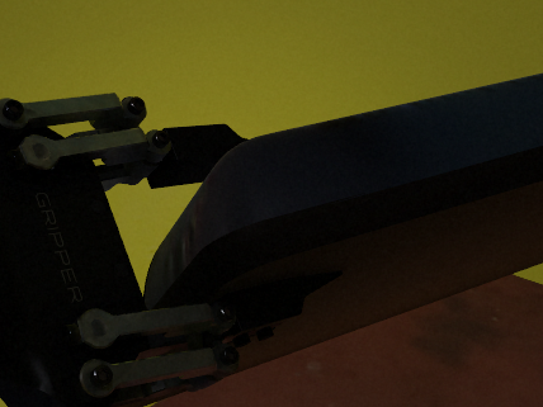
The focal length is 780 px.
Camera-to-spot at pixel (377, 189) range? Use inches. Return JSON. -> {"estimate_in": 9.4}
What's the depth of the spot at pixel (282, 162) in this frame? Use inches. Return JSON. -> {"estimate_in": 9.4}
Say which is nearer to the lens: the spot at pixel (37, 383) or the spot at pixel (226, 156). Return JSON. -> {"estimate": "spot at pixel (37, 383)"}
